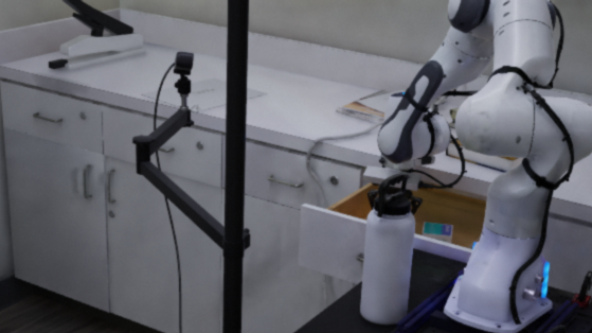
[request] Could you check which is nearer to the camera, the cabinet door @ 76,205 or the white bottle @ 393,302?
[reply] The white bottle, it seems.
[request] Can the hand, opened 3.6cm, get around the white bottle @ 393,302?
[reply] no
